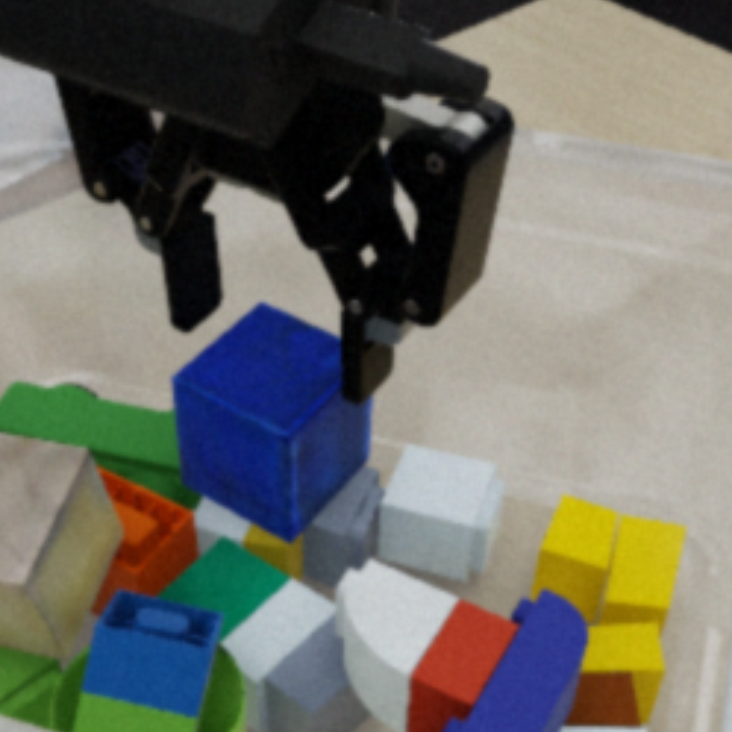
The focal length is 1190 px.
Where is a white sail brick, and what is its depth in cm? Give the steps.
Position in the image: (368, 621)
Endpoints: (358, 693), (405, 573)
Span in pixels = sqrt((405 - 358)^2 + (693 - 573)^2) = 129 px
Actual span ≈ 4.0 cm
Distance = focal length * actual span / span in pixels = 1190 * 4.0 / 129 = 36.9 cm
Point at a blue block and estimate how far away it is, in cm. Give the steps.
Position in the image: (277, 366)
Endpoints: (203, 352), (340, 490)
Span in pixels = sqrt((340 - 203)^2 + (490 - 352)^2) = 194 px
Actual span ≈ 7.0 cm
Distance = focal length * actual span / span in pixels = 1190 * 7.0 / 194 = 42.9 cm
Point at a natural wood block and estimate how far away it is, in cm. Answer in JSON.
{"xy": [19, 571], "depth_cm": 34.0}
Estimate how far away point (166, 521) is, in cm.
42.3
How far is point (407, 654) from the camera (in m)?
0.340
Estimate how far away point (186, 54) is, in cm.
20.1
